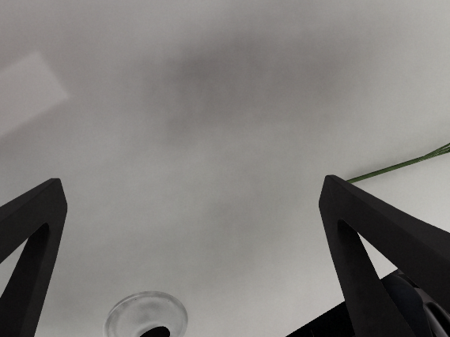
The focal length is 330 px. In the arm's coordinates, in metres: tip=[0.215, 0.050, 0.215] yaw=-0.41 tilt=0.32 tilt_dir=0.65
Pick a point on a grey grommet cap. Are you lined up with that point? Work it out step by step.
Grey grommet cap: pixel (143, 320)
Going straight down, the gripper lands at: (163, 112)
Error right in the picture ≈ -0.021 m
Error up in the picture ≈ -0.173 m
Picture right, in the arm's axes = (cos(yaw), sin(yaw)) = (cos(-0.41), sin(-0.41)) = (0.917, -0.399)
Picture up, in the arm's axes = (-sin(yaw), cos(yaw)) = (0.399, 0.917)
Move = error right × picture right + error up × picture up = -0.021 × (0.917, -0.399) + (-0.173) × (0.399, 0.917) = (-0.088, -0.150) m
New position = tip + move = (0.215, 0.050) + (-0.088, -0.150) = (0.127, -0.100) m
Length of the move = √((-0.088)² + (-0.150)²) = 0.174 m
Lined up (within 0.02 m)? 0.174 ≥ 0.02, so no
